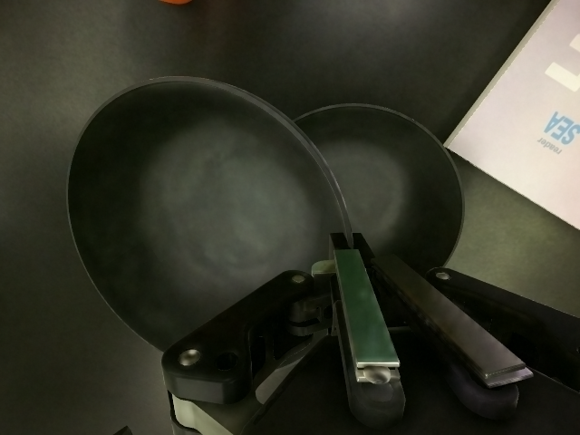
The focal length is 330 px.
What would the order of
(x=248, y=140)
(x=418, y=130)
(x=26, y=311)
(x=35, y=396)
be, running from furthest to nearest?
(x=35, y=396), (x=26, y=311), (x=418, y=130), (x=248, y=140)

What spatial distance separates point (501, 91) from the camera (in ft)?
0.811

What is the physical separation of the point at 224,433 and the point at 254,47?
286 mm

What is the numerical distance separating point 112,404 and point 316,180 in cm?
47.6

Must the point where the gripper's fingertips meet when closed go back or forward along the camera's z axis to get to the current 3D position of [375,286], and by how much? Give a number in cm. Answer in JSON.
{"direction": "back", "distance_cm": 4.6}

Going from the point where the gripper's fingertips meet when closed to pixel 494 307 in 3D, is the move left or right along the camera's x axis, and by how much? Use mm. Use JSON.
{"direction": "right", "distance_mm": 37}

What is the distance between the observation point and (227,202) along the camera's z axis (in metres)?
0.228

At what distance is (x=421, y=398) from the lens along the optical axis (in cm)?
7.5

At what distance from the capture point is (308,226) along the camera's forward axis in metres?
0.210

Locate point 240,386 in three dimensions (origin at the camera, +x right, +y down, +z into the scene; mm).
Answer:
(-12, 40, 78)

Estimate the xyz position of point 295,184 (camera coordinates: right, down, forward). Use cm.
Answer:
(0.4, -2.1, 20.6)

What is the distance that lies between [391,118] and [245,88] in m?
0.136

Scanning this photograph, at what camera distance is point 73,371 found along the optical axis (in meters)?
0.453

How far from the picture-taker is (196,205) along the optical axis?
0.236 metres

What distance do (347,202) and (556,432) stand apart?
0.813 ft

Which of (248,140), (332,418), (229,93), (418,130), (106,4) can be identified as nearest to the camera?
(332,418)

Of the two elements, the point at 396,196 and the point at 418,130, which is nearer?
the point at 418,130

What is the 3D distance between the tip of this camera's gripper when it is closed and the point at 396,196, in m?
0.148

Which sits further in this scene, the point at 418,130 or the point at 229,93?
the point at 418,130

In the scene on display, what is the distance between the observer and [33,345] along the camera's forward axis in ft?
1.474

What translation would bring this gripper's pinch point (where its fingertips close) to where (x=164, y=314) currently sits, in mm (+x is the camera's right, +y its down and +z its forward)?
(-116, 50, 58)

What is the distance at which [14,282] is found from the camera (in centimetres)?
41.7

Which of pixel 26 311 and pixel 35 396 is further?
pixel 35 396

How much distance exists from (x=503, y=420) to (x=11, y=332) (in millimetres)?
580

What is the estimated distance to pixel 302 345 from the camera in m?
0.120

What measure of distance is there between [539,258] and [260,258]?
0.853ft

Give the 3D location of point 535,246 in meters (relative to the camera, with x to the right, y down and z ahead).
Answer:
(0.223, 0.026, 0.299)
